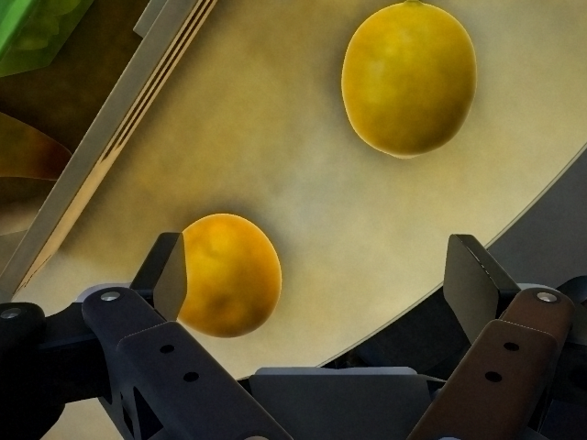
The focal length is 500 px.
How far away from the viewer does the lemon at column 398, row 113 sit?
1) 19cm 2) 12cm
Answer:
1
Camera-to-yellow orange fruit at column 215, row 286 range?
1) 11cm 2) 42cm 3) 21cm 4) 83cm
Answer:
3
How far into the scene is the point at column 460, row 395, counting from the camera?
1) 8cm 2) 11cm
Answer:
1
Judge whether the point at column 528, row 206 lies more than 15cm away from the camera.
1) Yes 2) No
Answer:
1
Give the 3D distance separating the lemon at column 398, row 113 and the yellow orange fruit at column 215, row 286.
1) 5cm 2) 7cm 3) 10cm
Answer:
3
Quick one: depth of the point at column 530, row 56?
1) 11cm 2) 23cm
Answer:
2
